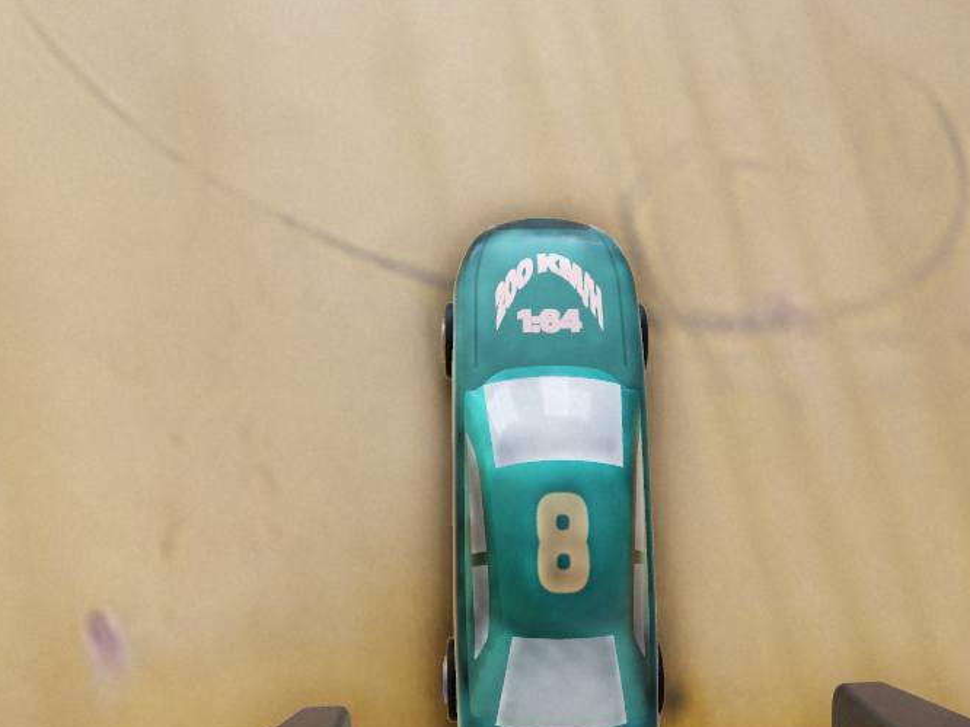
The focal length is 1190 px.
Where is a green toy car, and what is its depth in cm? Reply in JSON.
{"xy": [535, 634], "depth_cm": 12.8}
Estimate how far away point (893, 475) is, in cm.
15.4
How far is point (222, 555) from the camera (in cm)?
14.9
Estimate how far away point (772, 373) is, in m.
0.157
